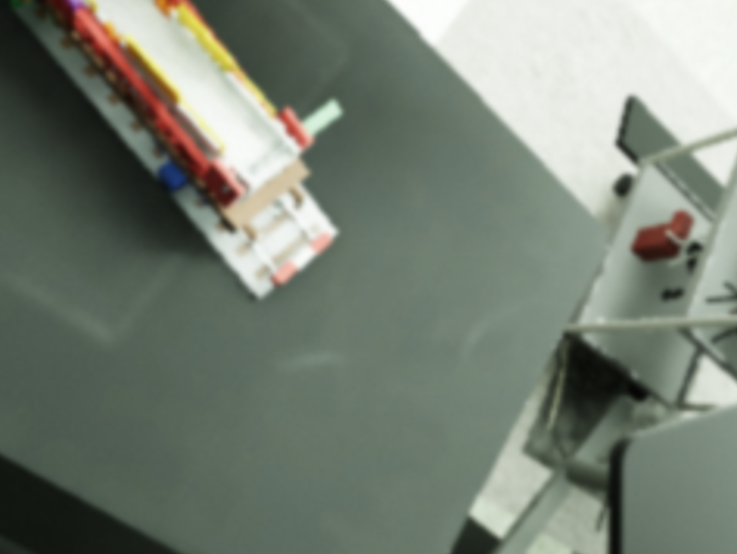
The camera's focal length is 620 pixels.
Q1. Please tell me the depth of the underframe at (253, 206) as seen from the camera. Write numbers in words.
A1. five hundred sixty-six millimetres

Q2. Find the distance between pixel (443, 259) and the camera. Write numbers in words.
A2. seven hundred fifteen millimetres

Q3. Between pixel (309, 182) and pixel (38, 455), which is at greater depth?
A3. pixel (309, 182)

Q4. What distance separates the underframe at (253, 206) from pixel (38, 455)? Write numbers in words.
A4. two hundred seventy-eight millimetres

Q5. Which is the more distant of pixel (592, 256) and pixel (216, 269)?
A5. pixel (592, 256)

